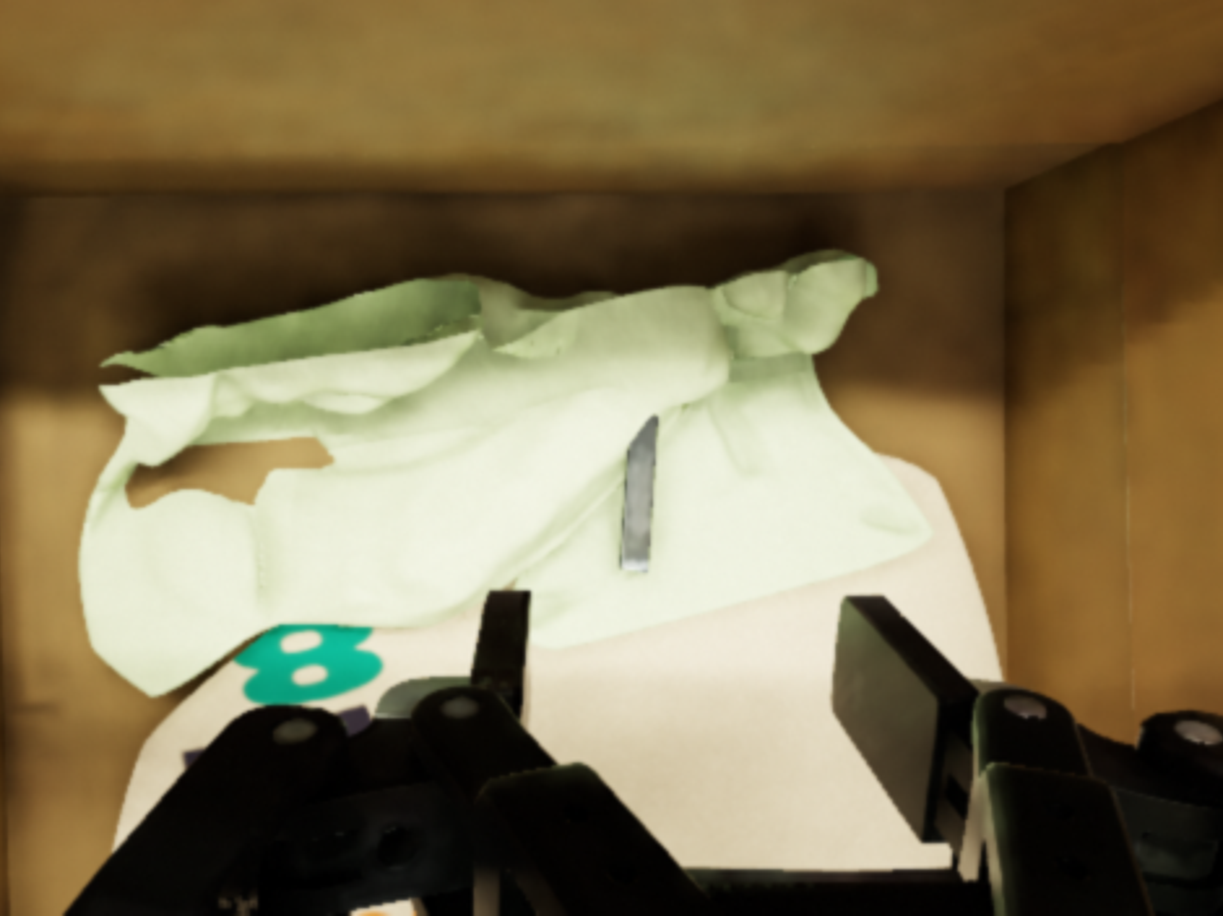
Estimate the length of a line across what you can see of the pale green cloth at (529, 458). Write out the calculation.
Actual span: about 24.9 cm
Endpoints: (86, 510), (843, 422)
Apparent span = sqrt((843 - 86)^2 + (510 - 422)^2) = 762 px
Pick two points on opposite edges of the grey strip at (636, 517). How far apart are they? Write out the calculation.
Actual span: about 4.6 cm
Endpoints: (633, 572), (643, 424)
Apparent span = sqrt((643 - 633)^2 + (572 - 424)^2) = 148 px
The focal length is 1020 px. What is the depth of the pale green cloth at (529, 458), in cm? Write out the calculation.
Distance = focal length * actual span / apparent span = 1020 * 24.9 / 762 = 33.3 cm
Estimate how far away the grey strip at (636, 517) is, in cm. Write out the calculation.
Distance = focal length * actual span / apparent span = 1020 * 4.6 / 148 = 31.7 cm
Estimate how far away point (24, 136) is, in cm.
24.2
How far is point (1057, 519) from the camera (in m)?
0.322
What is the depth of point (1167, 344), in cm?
26.7
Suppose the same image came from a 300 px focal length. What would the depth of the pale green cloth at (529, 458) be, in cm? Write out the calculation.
Distance = focal length * actual span / apparent span = 300 * 24.9 / 762 = 9.8 cm
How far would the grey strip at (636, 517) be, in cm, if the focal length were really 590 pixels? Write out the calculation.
Distance = focal length * actual span / apparent span = 590 * 4.6 / 148 = 18.3 cm
